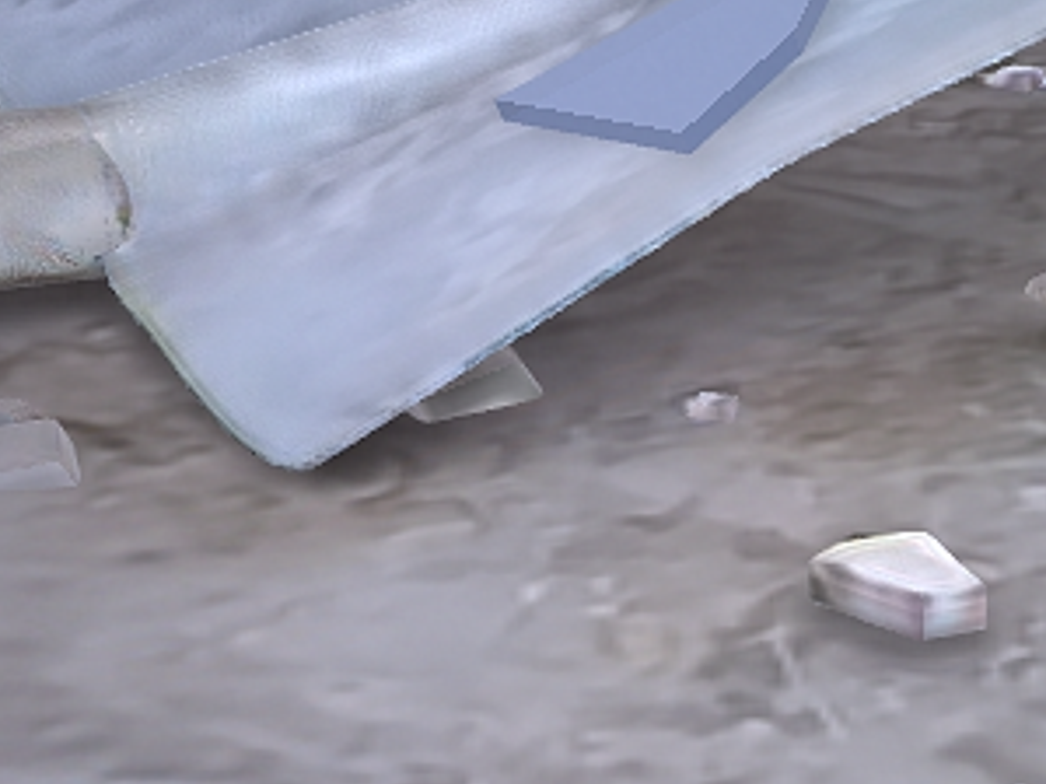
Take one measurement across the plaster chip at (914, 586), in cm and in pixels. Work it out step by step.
True span ≈ 3.2 cm
Opposite edges: (808, 586), (982, 586)
Span in the image = 982 − 808 = 174 px
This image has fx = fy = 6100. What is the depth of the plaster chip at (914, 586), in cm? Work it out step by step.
Distance = focal length × true span / span in the image = 6100 × 3.2 / 174 = 112.2 cm
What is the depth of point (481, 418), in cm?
113.7
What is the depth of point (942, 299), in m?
1.179
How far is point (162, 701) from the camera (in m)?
1.041
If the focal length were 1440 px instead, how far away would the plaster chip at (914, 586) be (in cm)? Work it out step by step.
Distance = focal length × true span / span in the image = 1440 × 3.2 / 174 = 26.5 cm
